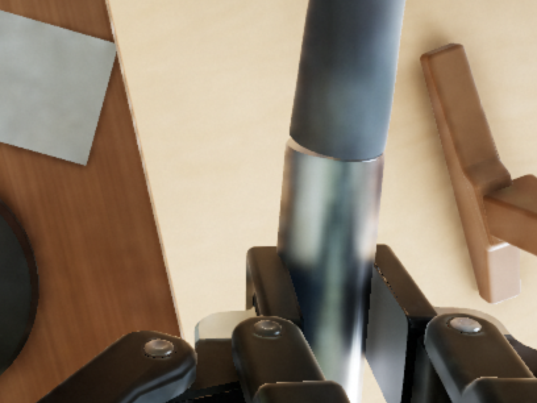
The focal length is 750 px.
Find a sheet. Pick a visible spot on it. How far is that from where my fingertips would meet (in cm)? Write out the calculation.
Where the fingertips would meet: pixel (314, 285), depth: about 17.0 cm
Sheet: pixel (19, 107), depth: about 96.0 cm
Forward = object depth - fingertip depth = 96.0 - 17.0 = 79.0 cm
Right of the fingertips: about -22.7 cm
Down from the fingertips: about -14.1 cm
Straight-line distance = sqrt(forward^2 + right^2 + down^2) = sqrt(79.0^2 + (-22.7)^2 + (-14.1)^2) = 83.4 cm
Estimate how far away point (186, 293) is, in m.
0.261
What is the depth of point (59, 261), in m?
1.029
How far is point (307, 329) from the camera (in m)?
0.154
